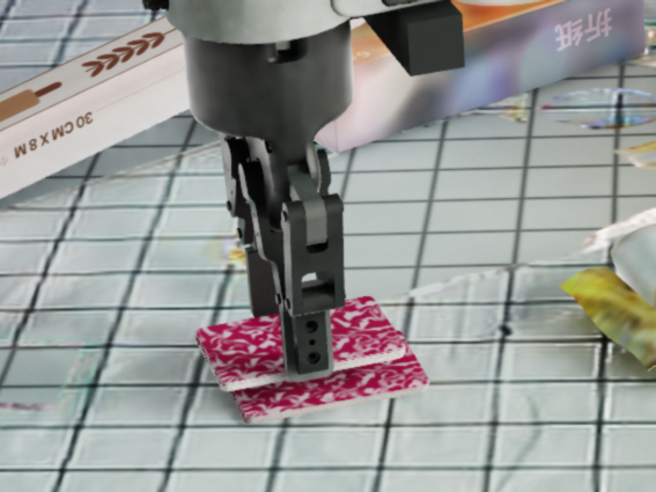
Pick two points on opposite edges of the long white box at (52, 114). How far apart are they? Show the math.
Real size ≈ 5.5 cm
Endpoints: (34, 76), (75, 163)
Size in pixels = √((75 − 34)² + (163 − 76)²) = 96 px
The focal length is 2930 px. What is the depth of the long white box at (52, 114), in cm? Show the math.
Distance = focal length × real size / size in pixels = 2930 × 5.5 / 96 = 167.9 cm
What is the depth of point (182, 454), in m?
1.33
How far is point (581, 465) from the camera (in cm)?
129.7
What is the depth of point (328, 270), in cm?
129.1
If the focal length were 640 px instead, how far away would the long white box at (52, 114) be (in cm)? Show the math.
Distance = focal length × real size / size in pixels = 640 × 5.5 / 96 = 36.7 cm
